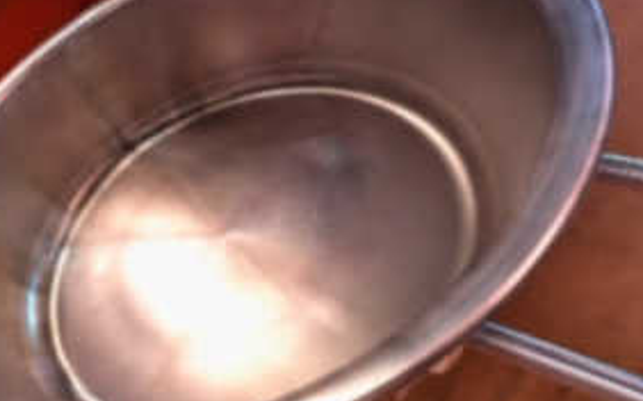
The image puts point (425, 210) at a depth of 7.9 cm.
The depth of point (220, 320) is 6.9 cm.
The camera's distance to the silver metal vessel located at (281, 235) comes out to 8.0 cm.
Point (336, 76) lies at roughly 10.4 cm from the camera.
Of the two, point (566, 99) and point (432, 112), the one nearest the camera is point (566, 99).
